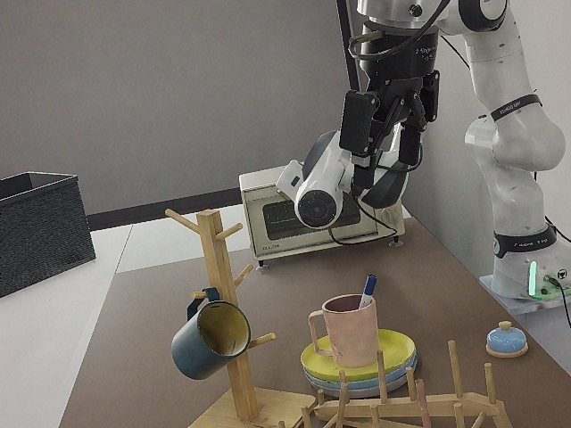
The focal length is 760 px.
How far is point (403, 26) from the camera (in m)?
0.717
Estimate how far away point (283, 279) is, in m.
1.713
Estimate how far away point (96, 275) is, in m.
1.967
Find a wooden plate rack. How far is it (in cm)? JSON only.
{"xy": [335, 408], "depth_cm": 109.3}
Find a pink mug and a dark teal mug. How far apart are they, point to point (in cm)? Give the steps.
Pink mug: pixel (361, 343), depth ≈ 119.2 cm
Dark teal mug: pixel (210, 345), depth ≈ 110.9 cm
Offset in the image plane ≈ 23.1 cm
Depth offset = 119.2 - 110.9 = 8.3 cm
Straight-line distance = sqrt(offset in the image plane^2 + depth offset^2) = sqrt(23.1^2 + 8.3^2) = 24.5 cm
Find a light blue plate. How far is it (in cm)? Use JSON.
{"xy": [364, 384], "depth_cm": 114.7}
